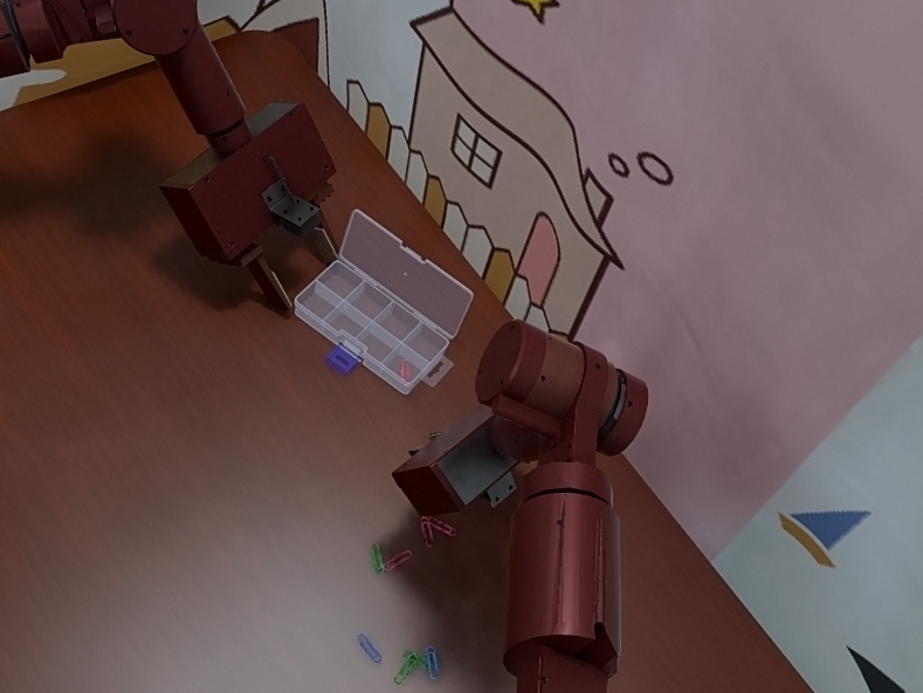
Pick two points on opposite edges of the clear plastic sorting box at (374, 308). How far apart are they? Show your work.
True span ≈ 15.4 cm
Edges: (323, 272), (452, 365)
Apparent span = √((452 − 323)² + (365 − 272)²) = 159 px
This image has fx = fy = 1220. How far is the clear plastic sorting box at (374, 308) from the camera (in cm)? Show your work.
Distance = focal length × true span / apparent span = 1220 × 15.4 / 159 = 118.2 cm
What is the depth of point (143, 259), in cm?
111.7
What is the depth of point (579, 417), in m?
0.764
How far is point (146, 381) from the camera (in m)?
1.059
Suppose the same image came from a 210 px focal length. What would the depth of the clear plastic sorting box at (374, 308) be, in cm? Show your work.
Distance = focal length × true span / apparent span = 210 × 15.4 / 159 = 20.3 cm
